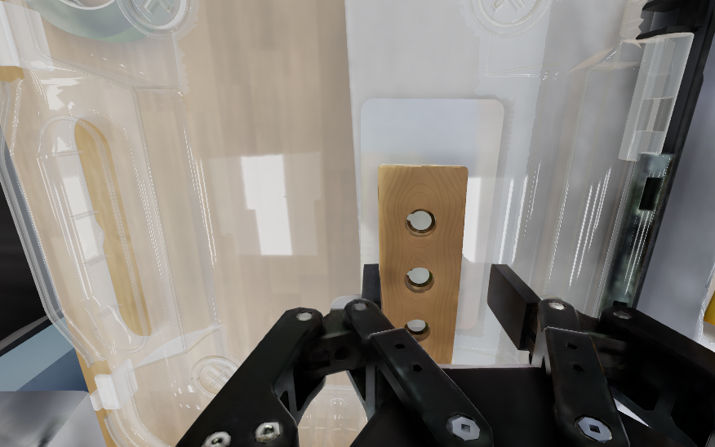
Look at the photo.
So is the block near (442, 234) further from the camera than 30 cm, would you say? (Y/N) N
What is the depth value of the spot at pixel (669, 2)? Answer in cm. Leave out the unit. 11.6
how far away is the block near (442, 234) from the spot at pixel (532, 301)
Answer in cm. Leave out the unit. 5.2
Guess how far the spot at pixel (250, 420) is from the lens. Answer in cm. Leave out the unit. 7.3
Report the depth value at the spot at pixel (339, 305). Answer in cm. Leave out the unit. 12.8
Please tell me the depth of the spot at pixel (437, 200) as seen from the camera. Answer in cm. Leave out the unit. 15.9
depth from camera for the spot at pixel (325, 359)
Answer in cm. Leave out the unit. 11.4
What's the distance between the spot at pixel (250, 420) and the spot at pixel (325, 359)? Answer in cm. Leave out the unit. 4.3
